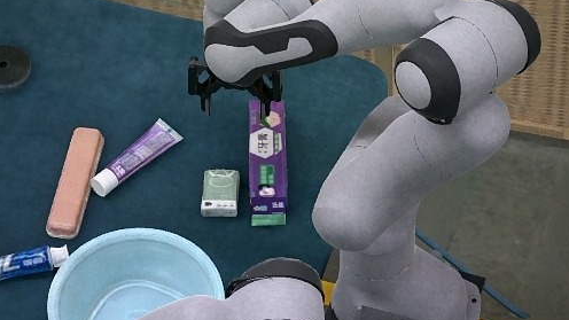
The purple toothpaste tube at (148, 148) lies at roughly four hundred sixty-six centimetres from the camera.
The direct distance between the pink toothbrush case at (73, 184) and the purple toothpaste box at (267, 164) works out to thirty centimetres.
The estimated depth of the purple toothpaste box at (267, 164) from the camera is four hundred sixty-one centimetres.
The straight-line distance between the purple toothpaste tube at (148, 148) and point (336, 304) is forty-two centimetres.
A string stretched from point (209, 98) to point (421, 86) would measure sixty-five centimetres.
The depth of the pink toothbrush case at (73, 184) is four hundred sixty-two centimetres.
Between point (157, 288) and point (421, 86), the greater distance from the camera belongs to point (157, 288).
